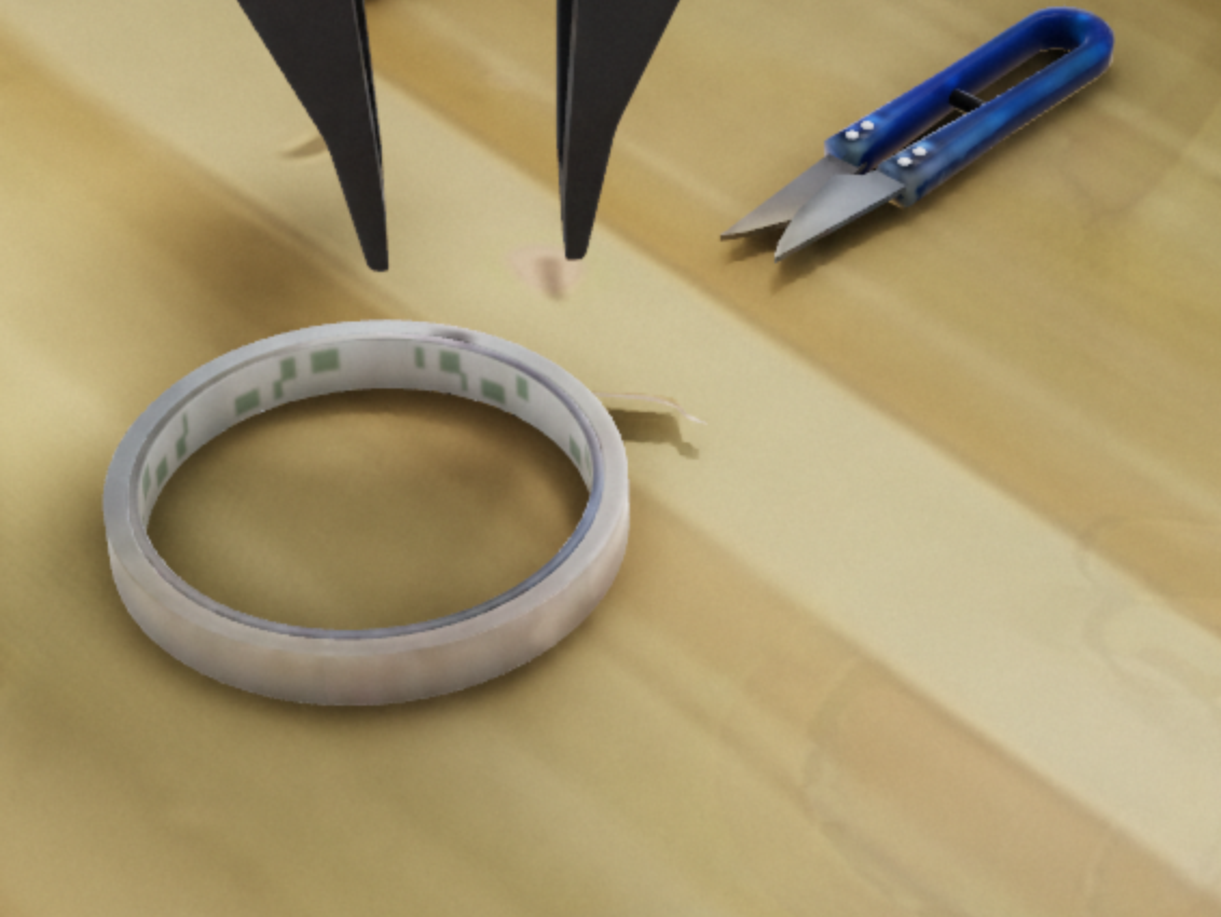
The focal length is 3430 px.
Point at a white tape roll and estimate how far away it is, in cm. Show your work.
Location: (259, 376)
Edge pixels: (127, 429), (605, 595)
Apparent size = √((605 − 127)² + (595 − 429)²) = 506 px
Real size ≈ 9.3 cm
Distance = focal length × real size / apparent size = 3430 × 9.3 / 506 = 63.0 cm
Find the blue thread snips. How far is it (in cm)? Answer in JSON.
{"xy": [818, 201], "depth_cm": 67.1}
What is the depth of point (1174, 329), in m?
0.650
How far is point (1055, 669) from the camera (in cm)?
57.6
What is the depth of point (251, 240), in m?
0.673
